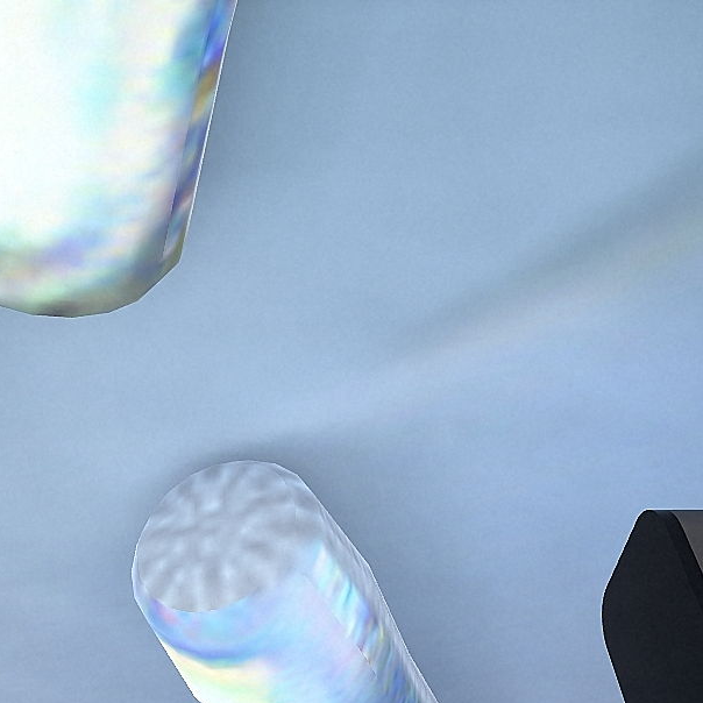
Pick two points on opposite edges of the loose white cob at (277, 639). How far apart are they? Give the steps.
Physical span ≈ 4.9 cm
Edge pixels: (193, 693), (374, 579)
Span in the image = √((374 − 193)² + (693 − 579)²) = 214 px
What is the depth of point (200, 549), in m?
0.216
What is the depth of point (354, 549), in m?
0.237
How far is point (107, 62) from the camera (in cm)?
12.9
